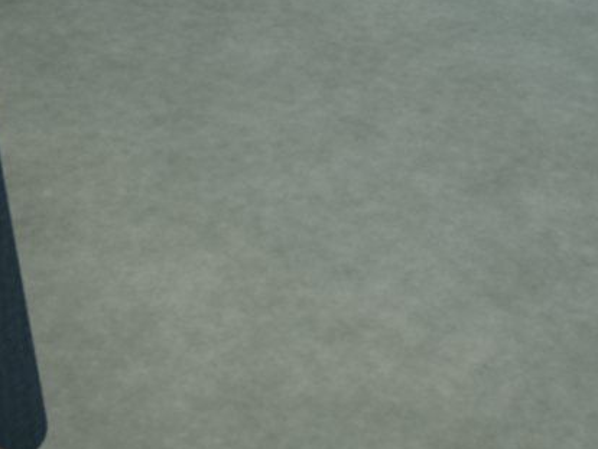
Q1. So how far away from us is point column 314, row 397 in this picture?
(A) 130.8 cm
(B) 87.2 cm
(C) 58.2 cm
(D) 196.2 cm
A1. A

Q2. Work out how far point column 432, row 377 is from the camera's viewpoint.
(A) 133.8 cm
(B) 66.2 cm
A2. A

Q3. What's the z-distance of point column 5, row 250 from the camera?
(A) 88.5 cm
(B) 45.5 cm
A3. B

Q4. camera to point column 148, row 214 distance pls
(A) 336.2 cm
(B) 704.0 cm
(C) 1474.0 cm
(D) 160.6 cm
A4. D

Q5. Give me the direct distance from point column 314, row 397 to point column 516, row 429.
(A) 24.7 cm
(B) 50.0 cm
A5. A

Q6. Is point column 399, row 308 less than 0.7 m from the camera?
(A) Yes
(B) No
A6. B

